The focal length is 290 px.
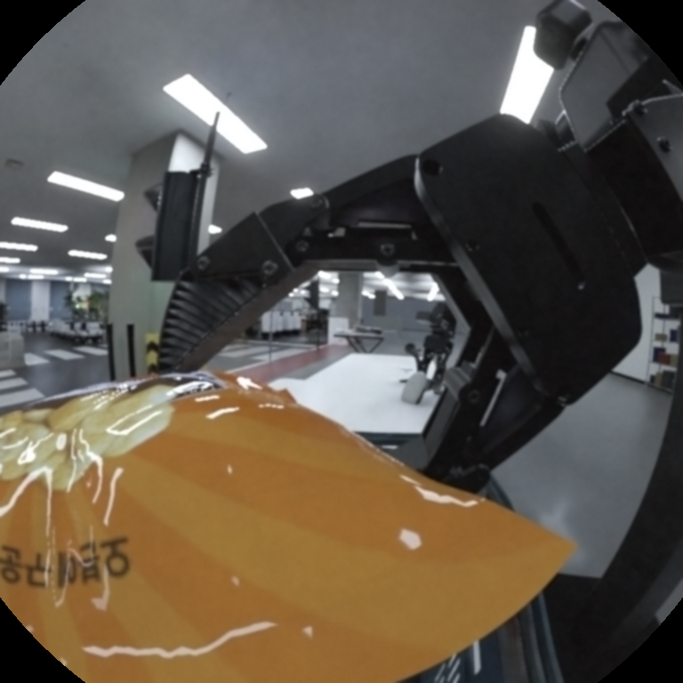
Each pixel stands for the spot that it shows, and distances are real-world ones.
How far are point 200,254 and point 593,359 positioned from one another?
0.13 metres

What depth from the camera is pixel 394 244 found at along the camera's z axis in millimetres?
82

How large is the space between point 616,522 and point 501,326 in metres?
1.94

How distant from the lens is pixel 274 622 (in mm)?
22

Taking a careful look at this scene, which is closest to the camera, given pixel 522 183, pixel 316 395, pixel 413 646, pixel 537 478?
pixel 413 646

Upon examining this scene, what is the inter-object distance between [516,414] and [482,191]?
7.1 cm

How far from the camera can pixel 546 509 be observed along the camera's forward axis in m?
1.18

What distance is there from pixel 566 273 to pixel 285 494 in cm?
8.1

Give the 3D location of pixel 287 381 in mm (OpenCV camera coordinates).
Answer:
(-193, 142, 1038)

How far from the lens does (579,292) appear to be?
0.197ft

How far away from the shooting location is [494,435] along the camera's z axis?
87 millimetres

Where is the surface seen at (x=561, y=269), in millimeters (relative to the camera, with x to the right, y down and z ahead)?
(58, -19, 60)

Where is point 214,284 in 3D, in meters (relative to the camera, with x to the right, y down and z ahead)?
(-0.043, -0.020, 0.093)

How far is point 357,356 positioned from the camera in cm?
206.4

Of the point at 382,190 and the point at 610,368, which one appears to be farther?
the point at 382,190

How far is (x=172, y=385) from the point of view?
0.07 m

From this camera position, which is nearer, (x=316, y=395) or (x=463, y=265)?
(x=463, y=265)

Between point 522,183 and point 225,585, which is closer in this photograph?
point 225,585

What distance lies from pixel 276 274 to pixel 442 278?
0.201 feet

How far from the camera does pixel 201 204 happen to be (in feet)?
5.06

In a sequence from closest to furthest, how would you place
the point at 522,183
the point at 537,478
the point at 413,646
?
the point at 413,646
the point at 522,183
the point at 537,478

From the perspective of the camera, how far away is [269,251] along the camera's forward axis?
8.7cm

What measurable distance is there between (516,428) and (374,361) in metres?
1.78
